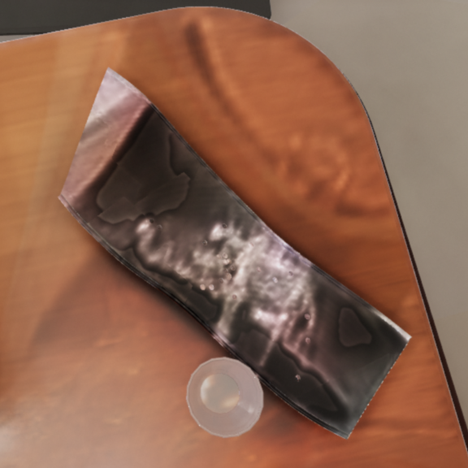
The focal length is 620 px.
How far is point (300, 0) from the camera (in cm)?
144.1
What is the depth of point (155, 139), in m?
0.50
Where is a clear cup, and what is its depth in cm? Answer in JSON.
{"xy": [214, 403], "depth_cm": 46.6}
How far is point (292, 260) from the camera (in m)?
0.48
